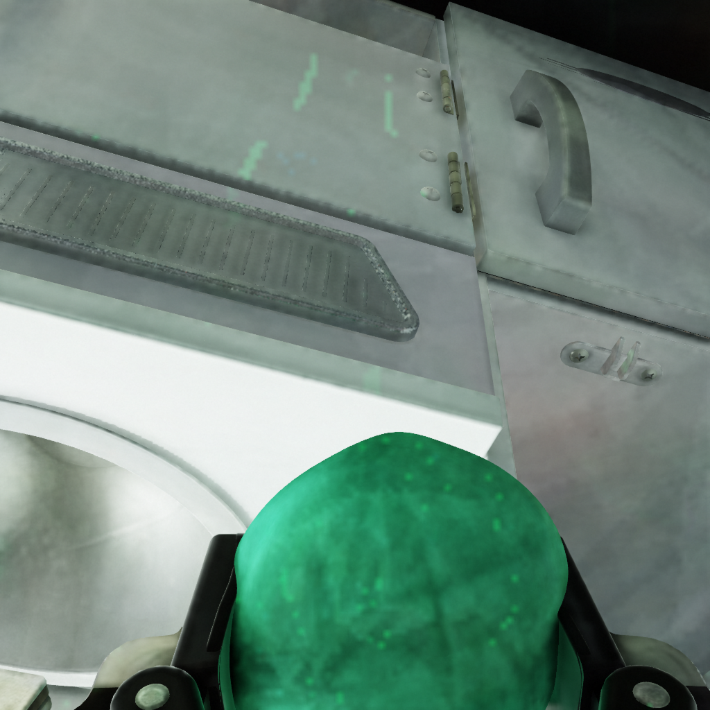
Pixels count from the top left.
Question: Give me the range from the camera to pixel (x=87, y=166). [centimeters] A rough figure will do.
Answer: 24

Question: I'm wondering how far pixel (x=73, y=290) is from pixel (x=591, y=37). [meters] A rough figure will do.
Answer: 0.49

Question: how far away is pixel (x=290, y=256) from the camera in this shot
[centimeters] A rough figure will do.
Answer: 23

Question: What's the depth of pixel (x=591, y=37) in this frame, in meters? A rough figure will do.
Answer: 0.56

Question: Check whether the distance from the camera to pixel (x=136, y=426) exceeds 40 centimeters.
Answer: no

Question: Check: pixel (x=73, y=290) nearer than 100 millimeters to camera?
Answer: no

